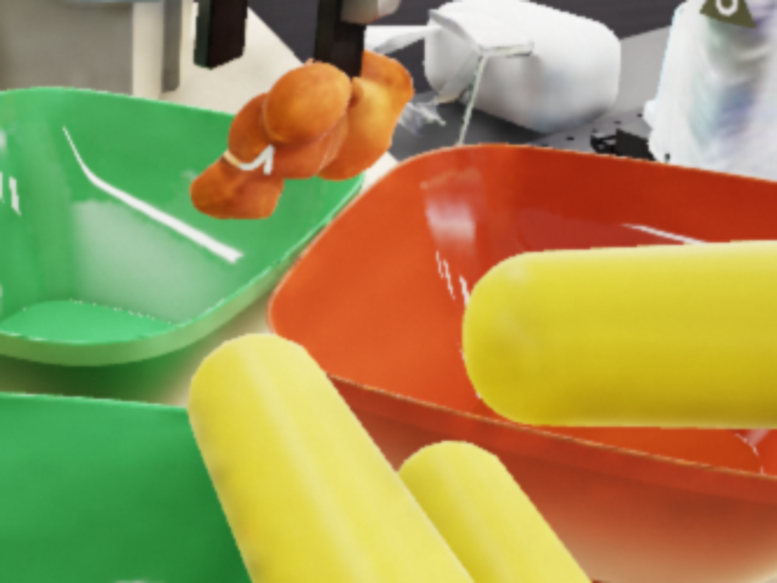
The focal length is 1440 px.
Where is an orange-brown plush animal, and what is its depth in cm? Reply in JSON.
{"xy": [269, 129], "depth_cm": 44.0}
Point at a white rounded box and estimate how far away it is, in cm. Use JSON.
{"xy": [547, 94], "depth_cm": 105.9}
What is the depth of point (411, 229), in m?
0.55
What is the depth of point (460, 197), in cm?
56.3
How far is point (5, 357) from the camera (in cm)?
44.5
